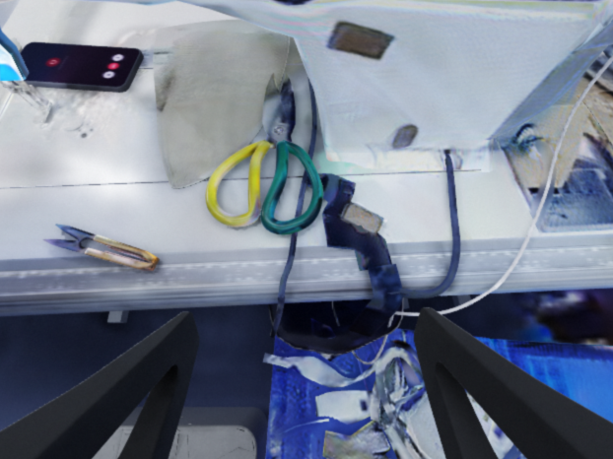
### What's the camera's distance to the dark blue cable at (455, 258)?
About 250 millimetres from the camera.

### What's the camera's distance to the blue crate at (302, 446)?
About 388 millimetres from the camera.

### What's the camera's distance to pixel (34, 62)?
About 346 millimetres from the camera.

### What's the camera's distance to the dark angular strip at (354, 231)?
About 260 millimetres from the camera.

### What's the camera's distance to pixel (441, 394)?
About 71 millimetres from the camera.

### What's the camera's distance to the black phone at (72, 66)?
About 343 millimetres from the camera.

